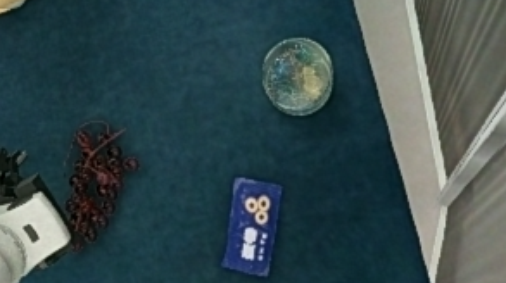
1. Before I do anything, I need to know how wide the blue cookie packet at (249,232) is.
Roughly 0.06 m.
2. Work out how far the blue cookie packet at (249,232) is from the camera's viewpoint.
Roughly 1.83 m.
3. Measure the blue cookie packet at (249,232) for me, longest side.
Roughly 0.12 m.
